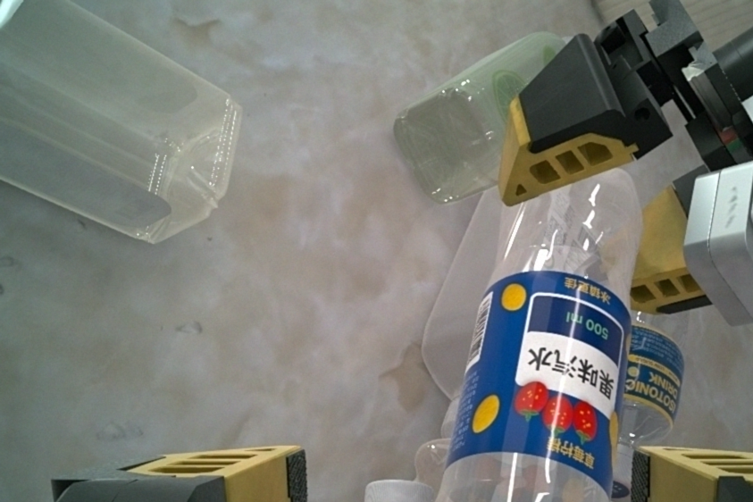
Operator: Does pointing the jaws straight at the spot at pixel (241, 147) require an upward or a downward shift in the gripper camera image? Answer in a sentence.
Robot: In the camera picture, the vertical way to aim at the spot at pixel (241, 147) is up.
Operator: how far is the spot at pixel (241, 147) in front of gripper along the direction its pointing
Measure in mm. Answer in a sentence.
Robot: Along the gripper's pointing direction, the spot at pixel (241, 147) lies ahead of the fingertips by 262 millimetres.
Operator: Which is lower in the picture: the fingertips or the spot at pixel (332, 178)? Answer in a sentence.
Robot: In the picture, the fingertips appear lower than the spot at pixel (332, 178).
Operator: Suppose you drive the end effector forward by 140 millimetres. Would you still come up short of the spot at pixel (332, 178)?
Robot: yep
